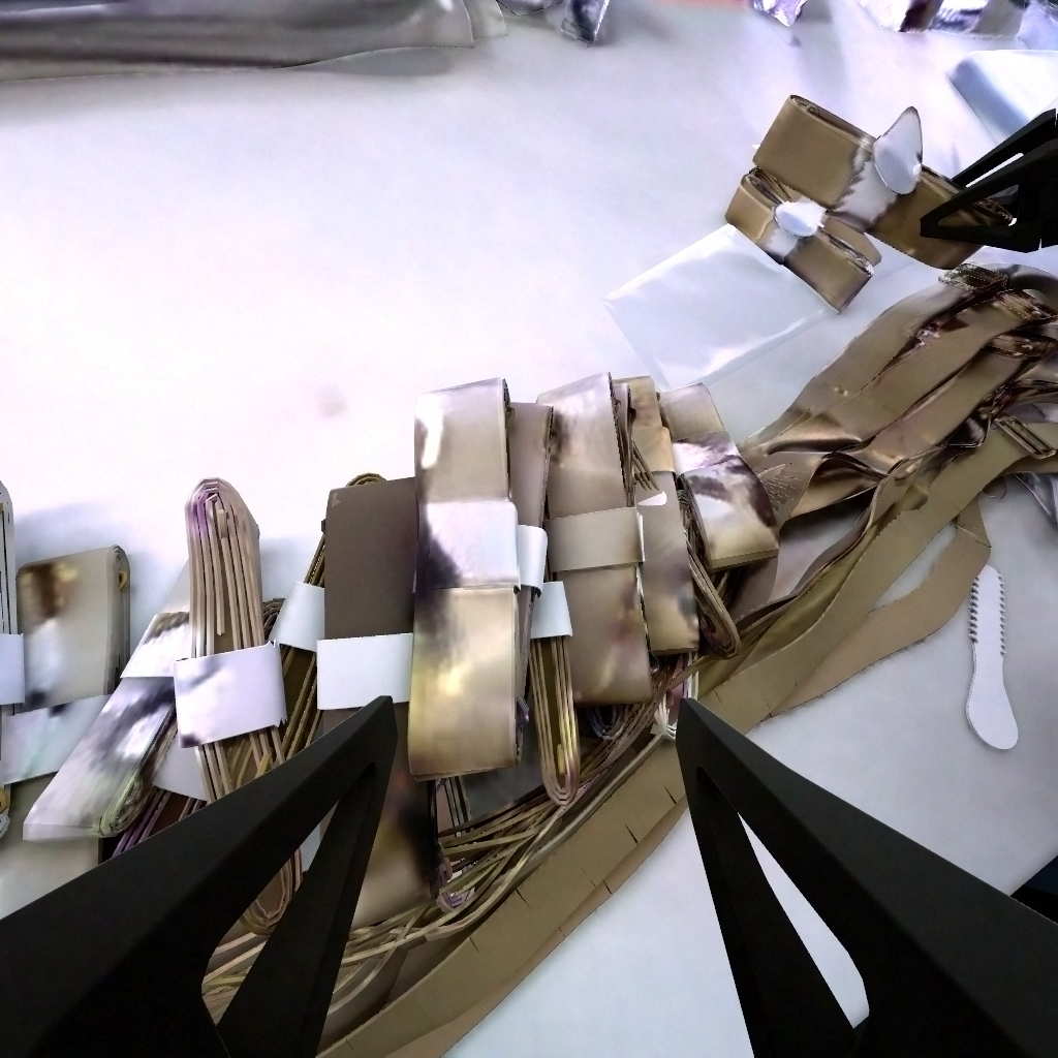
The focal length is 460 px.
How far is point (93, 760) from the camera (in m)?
0.23
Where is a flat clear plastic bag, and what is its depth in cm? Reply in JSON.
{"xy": [740, 290], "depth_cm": 52.7}
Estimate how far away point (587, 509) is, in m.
0.26
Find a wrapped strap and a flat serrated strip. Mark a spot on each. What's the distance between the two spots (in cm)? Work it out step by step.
Wrapped strap: at (461, 671), depth ≈ 19.4 cm
Flat serrated strip: at (997, 711), depth ≈ 39.9 cm
Offset across the image ≈ 44.7 cm
Depth offset = 39.9 - 19.4 = 20.5 cm
Distance = sqrt(offset across the image^2 + depth offset^2) = sqrt(44.7^2 + 20.5^2) = 49.2 cm
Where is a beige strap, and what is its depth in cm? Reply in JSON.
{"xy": [577, 861], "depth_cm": 27.1}
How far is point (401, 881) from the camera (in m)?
0.20
